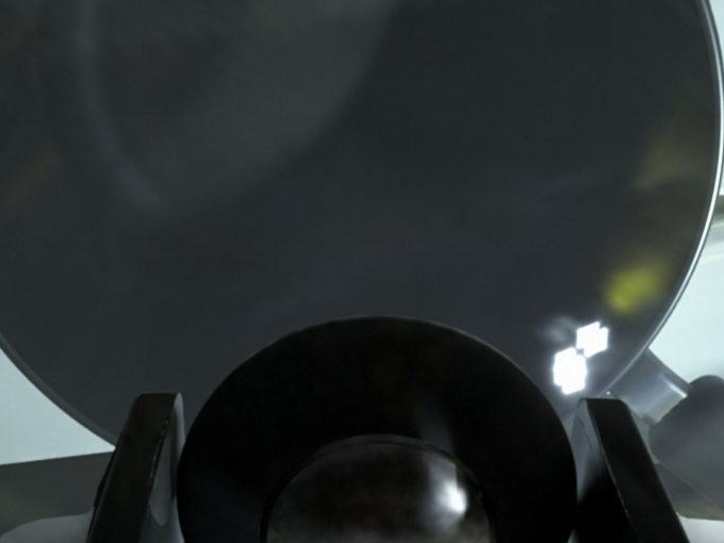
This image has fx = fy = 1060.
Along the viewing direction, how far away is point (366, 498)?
0.133 metres
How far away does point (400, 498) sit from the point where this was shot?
0.133 metres
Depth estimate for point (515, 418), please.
0.136 metres
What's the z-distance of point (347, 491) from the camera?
0.133 metres
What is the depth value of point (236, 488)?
0.137 metres
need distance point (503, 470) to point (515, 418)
0.007 metres
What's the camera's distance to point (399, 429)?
0.132 metres
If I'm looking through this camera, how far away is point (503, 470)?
0.136 metres
